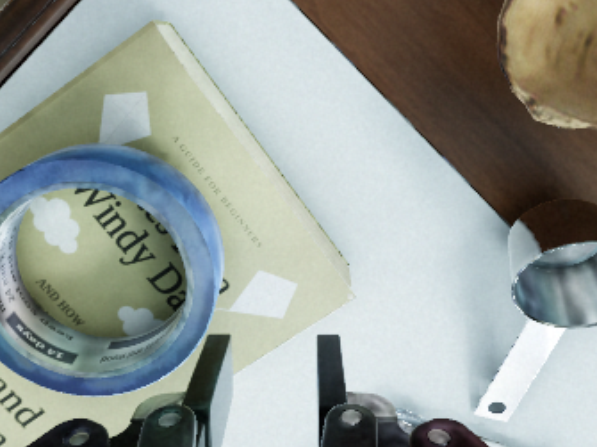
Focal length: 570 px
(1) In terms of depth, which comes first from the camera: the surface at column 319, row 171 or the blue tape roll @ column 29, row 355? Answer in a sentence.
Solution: The nearer to the camera, of the surface at column 319, row 171 and the blue tape roll @ column 29, row 355, is the blue tape roll @ column 29, row 355.
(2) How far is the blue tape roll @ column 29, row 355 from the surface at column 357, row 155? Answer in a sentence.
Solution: A string stretched from the blue tape roll @ column 29, row 355 to the surface at column 357, row 155 would measure 154 millimeters.
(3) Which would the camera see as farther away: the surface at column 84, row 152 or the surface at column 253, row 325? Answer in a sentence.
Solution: Between the surface at column 84, row 152 and the surface at column 253, row 325, the one lying at greater depth is the surface at column 253, row 325.
